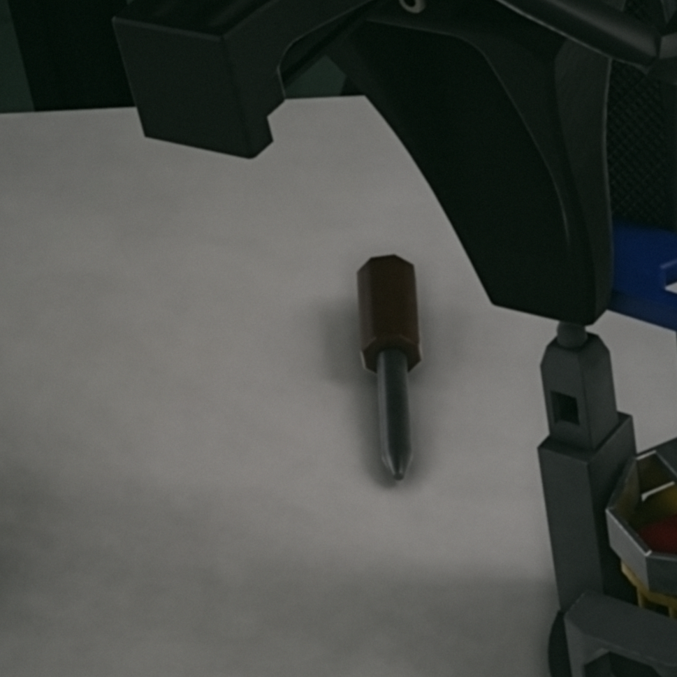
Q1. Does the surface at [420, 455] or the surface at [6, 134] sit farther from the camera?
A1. the surface at [6, 134]

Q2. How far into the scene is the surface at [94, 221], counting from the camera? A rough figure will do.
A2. 70 centimetres

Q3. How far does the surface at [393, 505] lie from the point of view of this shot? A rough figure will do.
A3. 60 centimetres

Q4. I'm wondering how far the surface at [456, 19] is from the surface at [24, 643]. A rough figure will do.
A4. 19 centimetres

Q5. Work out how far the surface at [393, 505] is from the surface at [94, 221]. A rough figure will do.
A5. 13 centimetres

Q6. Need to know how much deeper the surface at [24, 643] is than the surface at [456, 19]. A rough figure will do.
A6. 13 centimetres

